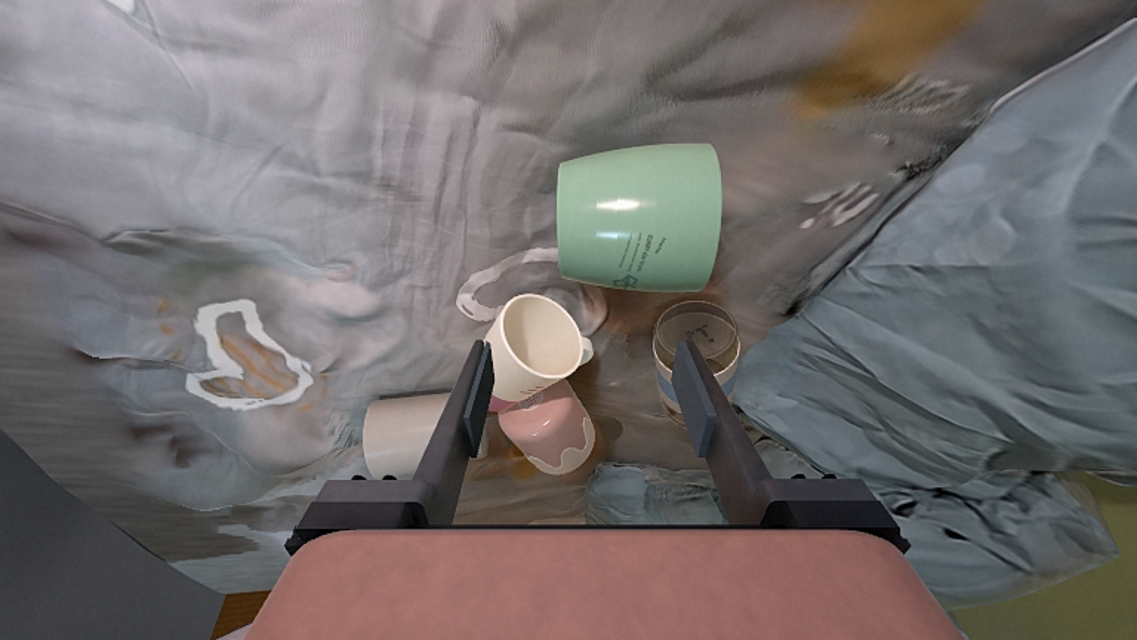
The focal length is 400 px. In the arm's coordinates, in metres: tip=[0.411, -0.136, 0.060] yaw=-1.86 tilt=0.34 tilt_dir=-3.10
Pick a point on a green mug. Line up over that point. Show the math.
Green mug: at (601, 240)
Going straight down, the gripper lands at: (562, 234)
Gap right in the picture: about 0.021 m
Gap up in the picture: about 0.001 m
Picture right, in the arm's axes = (cos(yaw), sin(yaw)) = (cos(-1.86), sin(-1.86)) = (-0.285, -0.958)
Picture up, in the arm's axes = (-sin(yaw), cos(yaw)) = (0.958, -0.285)
Move = gap right * picture right + gap up * picture up = 0.021 * (-0.285, -0.958) + 0.001 * (0.958, -0.285) = (-0.005, -0.020) m
New position = tip + move = (0.411, -0.136) + (-0.005, -0.020) = (0.406, -0.156) m
Distance to move = sqrt((-0.005)^2 + (-0.020)^2) = 0.021 m
Lined up before moving (within 0.02 m)? 0.021 >= 0.02, so no
